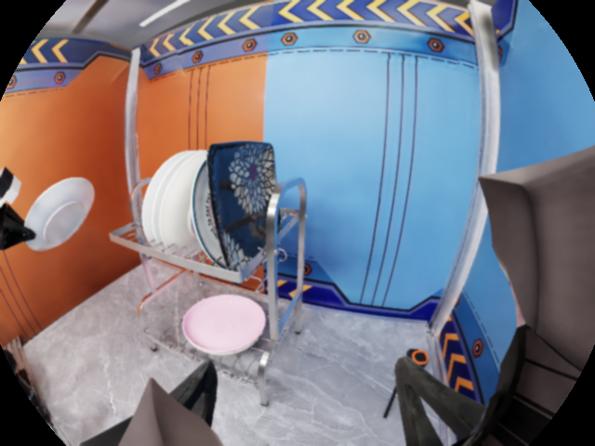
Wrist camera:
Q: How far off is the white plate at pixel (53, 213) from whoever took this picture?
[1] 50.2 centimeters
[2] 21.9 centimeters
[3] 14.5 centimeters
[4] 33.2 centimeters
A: 2
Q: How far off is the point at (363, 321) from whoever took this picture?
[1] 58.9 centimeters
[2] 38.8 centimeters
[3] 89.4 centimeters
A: 1
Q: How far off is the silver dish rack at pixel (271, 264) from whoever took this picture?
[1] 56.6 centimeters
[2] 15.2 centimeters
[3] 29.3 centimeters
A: 3
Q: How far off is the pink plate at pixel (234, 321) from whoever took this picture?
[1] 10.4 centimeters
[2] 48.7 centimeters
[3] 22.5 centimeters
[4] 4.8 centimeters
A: 2
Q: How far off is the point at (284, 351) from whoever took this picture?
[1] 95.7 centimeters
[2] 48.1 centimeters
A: 2
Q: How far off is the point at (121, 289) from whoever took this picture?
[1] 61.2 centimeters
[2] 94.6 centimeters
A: 1
